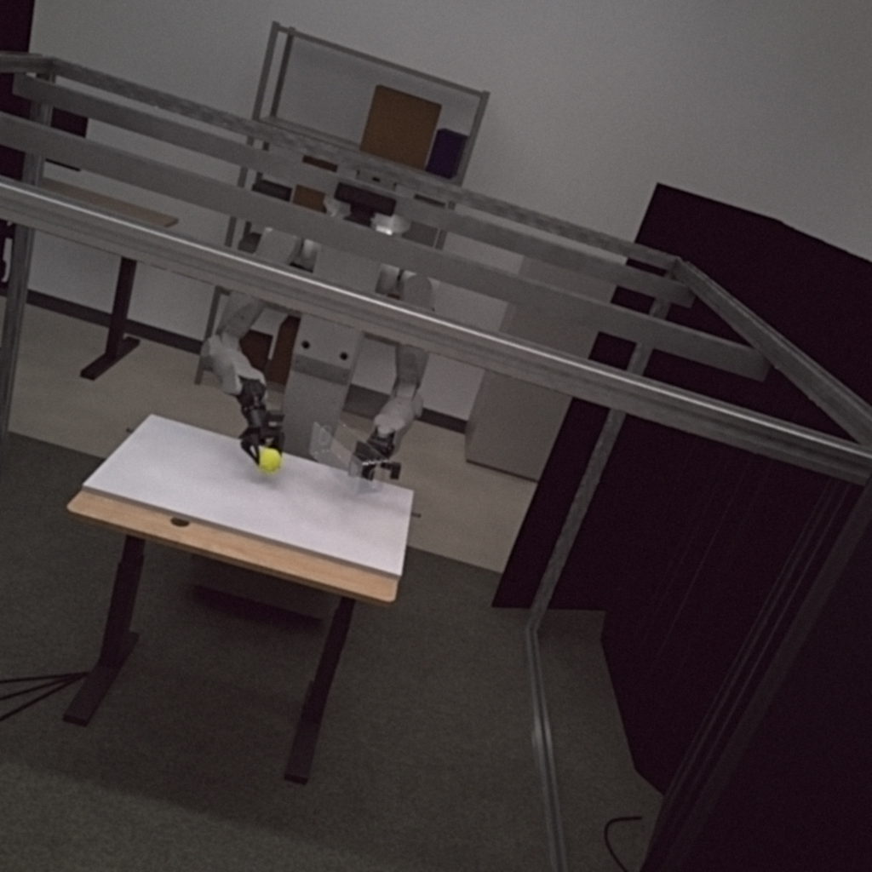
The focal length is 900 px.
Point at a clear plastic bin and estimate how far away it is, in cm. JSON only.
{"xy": [332, 448], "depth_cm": 231.5}
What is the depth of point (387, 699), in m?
2.834
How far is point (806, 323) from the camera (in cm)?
261.2
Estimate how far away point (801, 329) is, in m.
2.623
